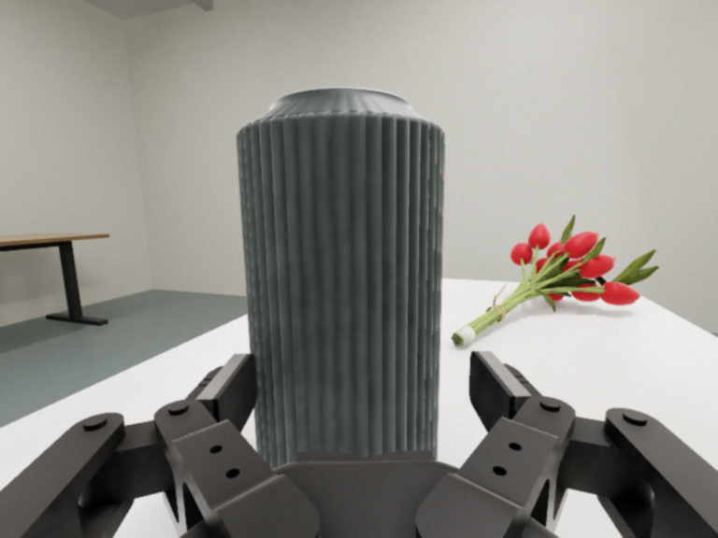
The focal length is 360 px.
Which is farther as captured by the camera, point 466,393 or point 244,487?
point 466,393

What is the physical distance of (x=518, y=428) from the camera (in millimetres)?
80

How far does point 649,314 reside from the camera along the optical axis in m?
0.507

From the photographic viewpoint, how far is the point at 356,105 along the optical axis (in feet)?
0.428

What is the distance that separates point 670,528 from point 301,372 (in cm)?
11.1

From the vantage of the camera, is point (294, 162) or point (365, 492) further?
point (294, 162)

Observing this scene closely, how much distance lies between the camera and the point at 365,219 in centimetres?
13.2

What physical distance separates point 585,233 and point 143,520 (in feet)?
1.900

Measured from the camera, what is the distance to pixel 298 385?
0.472 ft

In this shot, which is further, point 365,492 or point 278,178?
point 278,178

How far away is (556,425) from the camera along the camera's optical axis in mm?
89

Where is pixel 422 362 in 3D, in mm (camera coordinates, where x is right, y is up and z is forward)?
(27, -40, 154)

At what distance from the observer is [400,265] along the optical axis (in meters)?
0.139

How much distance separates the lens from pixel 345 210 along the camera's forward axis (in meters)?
0.130

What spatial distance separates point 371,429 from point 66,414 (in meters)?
0.267

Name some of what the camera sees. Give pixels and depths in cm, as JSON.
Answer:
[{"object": "red flowers", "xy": [556, 281], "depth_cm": 52.8}]

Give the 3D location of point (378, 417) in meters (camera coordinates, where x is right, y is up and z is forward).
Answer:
(0.008, -0.060, 0.145)

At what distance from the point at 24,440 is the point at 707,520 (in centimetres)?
34.8
